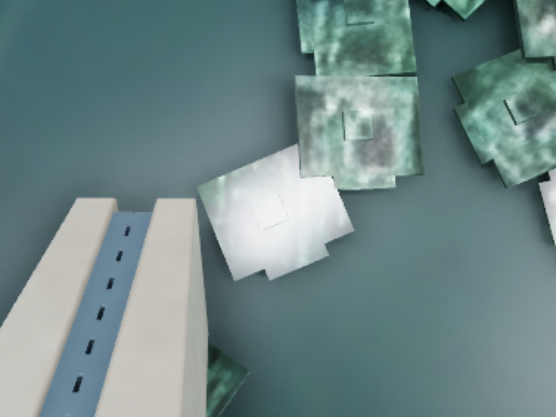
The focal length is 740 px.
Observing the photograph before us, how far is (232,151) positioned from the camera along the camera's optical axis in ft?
0.316

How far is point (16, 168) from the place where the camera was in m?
0.097

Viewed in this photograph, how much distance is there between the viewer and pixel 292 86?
97mm

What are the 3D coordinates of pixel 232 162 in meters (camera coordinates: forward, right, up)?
(0.096, -0.006, 0.006)

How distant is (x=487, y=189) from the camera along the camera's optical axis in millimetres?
95

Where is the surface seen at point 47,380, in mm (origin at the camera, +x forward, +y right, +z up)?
(59, -18, -14)

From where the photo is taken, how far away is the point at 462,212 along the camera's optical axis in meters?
0.095

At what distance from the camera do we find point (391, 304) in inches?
3.67

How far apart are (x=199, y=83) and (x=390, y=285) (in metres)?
0.036

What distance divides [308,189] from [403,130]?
0.57 inches

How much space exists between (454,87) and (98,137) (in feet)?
0.155

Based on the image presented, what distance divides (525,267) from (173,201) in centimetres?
4.6

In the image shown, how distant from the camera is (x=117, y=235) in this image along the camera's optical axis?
76 millimetres

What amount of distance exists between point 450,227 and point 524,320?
0.015 metres

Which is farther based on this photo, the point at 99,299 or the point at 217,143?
the point at 217,143

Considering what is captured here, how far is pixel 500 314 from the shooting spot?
0.093 m

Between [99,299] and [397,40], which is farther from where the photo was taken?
[397,40]

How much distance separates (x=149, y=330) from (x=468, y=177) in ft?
0.163

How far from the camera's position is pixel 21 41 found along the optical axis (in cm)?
9.9

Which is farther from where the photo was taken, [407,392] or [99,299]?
[407,392]

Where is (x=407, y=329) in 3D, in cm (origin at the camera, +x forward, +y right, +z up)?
(9.3, 1.6, -1.5)
